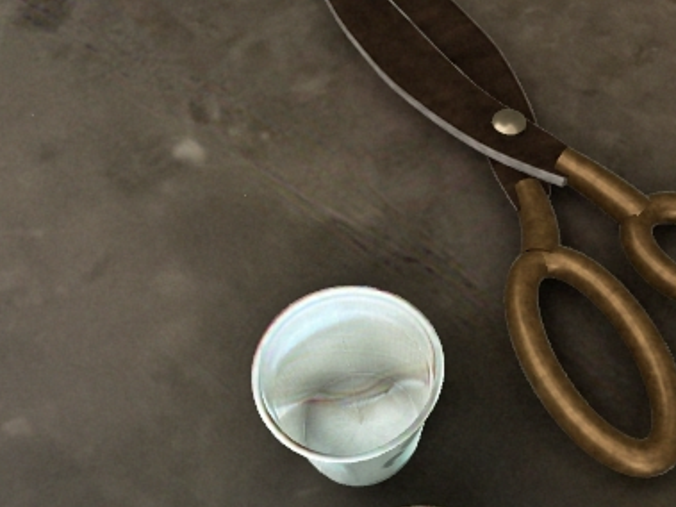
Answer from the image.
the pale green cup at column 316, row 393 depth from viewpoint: 12.0 inches
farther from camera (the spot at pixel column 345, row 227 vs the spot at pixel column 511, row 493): the spot at pixel column 345, row 227
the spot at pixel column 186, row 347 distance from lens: 12.8 inches
